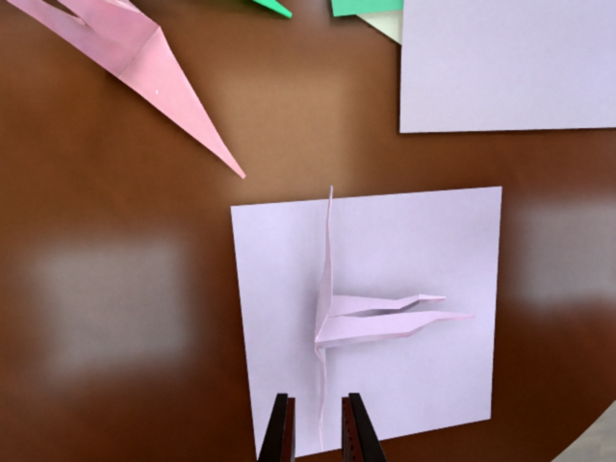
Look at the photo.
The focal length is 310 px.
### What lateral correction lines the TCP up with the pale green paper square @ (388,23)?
Looks like 3.4 centimeters right.

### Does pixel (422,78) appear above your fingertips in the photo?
Yes.

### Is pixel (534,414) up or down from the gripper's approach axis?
To aim directly at pixel (534,414), the end effector must shift, in its own frame, down.

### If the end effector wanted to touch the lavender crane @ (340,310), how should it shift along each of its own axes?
It's 1.1 centimeters right, 3.8 centimeters up and 2.8 centimeters forward in the gripper's frame.

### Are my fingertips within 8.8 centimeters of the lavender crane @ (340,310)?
yes

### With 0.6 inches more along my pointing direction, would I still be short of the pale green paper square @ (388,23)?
yes

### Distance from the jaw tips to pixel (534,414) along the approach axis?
Approx. 7.8 centimeters.

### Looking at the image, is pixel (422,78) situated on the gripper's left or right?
Right, as far as I can tell.

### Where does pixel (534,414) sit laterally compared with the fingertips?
14.5 centimeters right or so.

